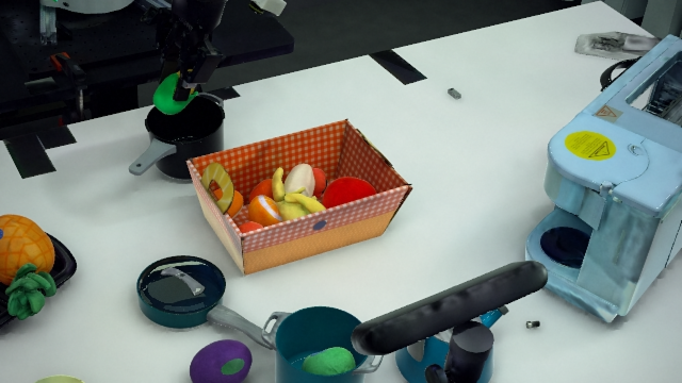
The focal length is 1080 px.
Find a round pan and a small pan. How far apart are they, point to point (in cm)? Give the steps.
Round pan: at (164, 290), depth ≈ 137.4 cm
Small pan: at (212, 315), depth ≈ 136.5 cm
Offset in the image plane ≈ 6.9 cm
Depth offset = 137.4 - 136.5 = 0.9 cm
Total distance = √(offset in the image plane² + depth offset²) = √(6.9² + 0.9²) = 7.0 cm
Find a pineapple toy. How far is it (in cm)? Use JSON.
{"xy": [34, 245], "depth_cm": 136.1}
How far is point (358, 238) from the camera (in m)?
1.526
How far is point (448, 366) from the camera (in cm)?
87.9
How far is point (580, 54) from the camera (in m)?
2.018
